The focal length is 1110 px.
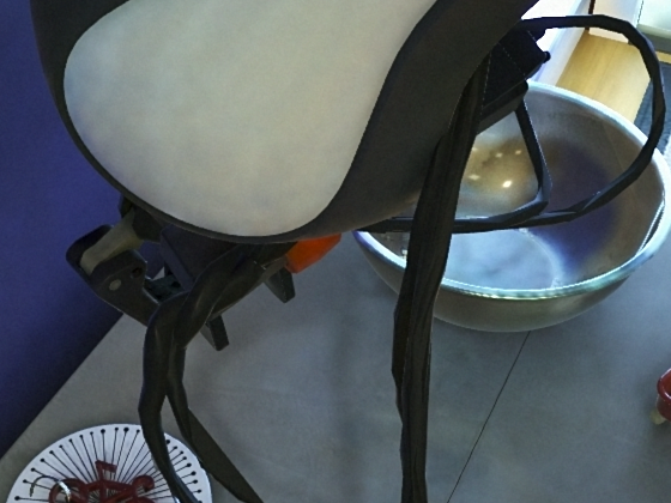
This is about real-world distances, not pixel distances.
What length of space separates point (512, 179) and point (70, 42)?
529mm

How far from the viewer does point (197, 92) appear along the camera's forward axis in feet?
0.703

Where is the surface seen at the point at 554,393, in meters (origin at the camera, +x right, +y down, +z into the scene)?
(0.122, 0.080, 0.621)

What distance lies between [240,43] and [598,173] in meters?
0.523

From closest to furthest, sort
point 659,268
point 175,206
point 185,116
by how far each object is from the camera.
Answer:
1. point 185,116
2. point 175,206
3. point 659,268

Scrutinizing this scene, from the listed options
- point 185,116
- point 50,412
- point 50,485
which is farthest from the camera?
point 50,412

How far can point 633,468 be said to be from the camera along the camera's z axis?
0.585 meters

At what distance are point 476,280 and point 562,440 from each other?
0.123 metres

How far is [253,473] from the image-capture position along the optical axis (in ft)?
1.900

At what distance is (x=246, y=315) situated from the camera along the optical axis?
2.164 ft

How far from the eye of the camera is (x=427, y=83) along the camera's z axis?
0.677 ft

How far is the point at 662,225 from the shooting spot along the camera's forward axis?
1.992ft

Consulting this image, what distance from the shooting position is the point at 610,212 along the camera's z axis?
684 millimetres

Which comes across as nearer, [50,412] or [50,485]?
[50,485]

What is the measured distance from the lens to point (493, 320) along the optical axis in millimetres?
596

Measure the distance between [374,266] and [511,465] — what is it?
0.431 ft

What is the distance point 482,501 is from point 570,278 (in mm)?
171

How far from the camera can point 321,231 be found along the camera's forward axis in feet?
0.804

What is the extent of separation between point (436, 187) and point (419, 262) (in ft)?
0.053

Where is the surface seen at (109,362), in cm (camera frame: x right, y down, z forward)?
(-13.0, 6.4, 63.2)

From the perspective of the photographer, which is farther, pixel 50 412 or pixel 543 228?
pixel 543 228

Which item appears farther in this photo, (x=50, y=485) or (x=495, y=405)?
(x=495, y=405)

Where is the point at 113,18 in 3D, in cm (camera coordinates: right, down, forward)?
(-4.3, -4.5, 21.5)
